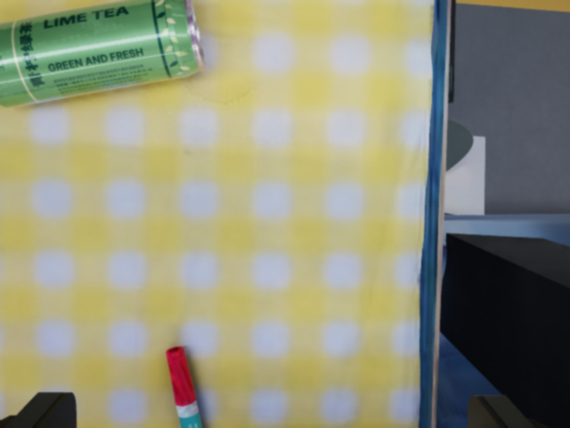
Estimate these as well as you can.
1. Is the camera more than 1100 millimetres away from the point at 158,63? (Y/N)
N
2. how far away is the point at 294,386 from the point at 103,282
168 millimetres
3. How far from the camera would you say the point at 243,81 is?
476 millimetres
4. Depth reading at the point at 294,386?
502 millimetres
5. Estimate the camera's range to the point at 196,192.
483 millimetres
6. Taking depth into account, what's the distance between the point at 158,63 and the point at 243,81?
74 millimetres
7. What depth does the camera see the point at 103,282 at?
487 millimetres
8. Say how far the point at 109,399 is from the point at 131,188.
165 millimetres
